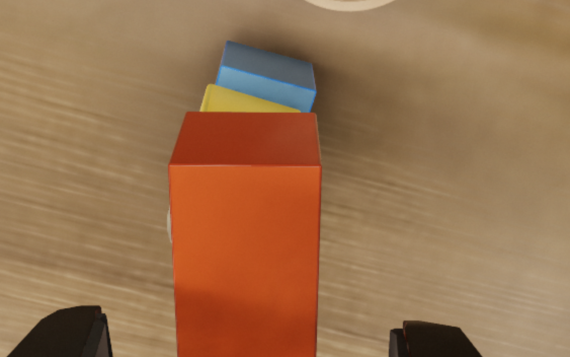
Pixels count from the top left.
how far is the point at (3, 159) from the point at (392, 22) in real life 14.2 cm
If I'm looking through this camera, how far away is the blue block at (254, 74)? 22.8 cm
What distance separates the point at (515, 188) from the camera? 27.8 cm
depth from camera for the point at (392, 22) 25.3 cm
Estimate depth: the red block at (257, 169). 14.4 cm
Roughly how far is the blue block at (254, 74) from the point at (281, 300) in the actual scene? 9.1 cm
